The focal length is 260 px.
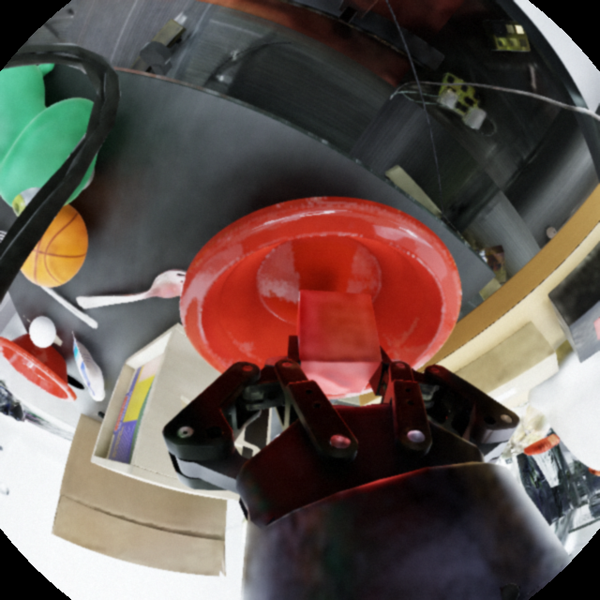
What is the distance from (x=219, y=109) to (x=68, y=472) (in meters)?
0.88

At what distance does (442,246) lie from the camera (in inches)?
4.28

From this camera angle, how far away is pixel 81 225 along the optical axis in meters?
0.13

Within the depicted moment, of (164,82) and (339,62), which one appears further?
(339,62)

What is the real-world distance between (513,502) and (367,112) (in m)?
0.90

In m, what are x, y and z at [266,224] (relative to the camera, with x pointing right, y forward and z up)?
(-0.013, 0.100, 0.030)

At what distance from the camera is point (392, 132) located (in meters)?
0.69

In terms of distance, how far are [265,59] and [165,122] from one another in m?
0.74

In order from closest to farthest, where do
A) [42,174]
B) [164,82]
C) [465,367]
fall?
[42,174] < [164,82] < [465,367]

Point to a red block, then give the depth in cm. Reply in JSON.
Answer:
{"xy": [352, 357], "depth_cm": 13.4}

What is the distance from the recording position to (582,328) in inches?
5.08

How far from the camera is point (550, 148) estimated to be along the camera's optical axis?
59.0 centimetres

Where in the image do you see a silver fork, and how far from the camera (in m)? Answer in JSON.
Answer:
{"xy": [171, 289], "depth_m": 0.190}

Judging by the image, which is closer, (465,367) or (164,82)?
(164,82)

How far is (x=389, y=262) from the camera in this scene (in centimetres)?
15.9

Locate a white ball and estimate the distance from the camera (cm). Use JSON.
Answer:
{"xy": [38, 331], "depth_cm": 19.9}

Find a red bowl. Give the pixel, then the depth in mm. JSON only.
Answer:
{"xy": [52, 382], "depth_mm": 306}

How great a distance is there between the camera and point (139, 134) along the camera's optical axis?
0.359 feet

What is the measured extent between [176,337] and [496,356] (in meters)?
0.31

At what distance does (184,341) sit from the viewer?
0.719ft

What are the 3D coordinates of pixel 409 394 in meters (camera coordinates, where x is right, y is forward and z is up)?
(0.043, 0.092, -0.037)

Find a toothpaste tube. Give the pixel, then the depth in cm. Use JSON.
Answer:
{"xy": [92, 382], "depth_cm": 28.0}
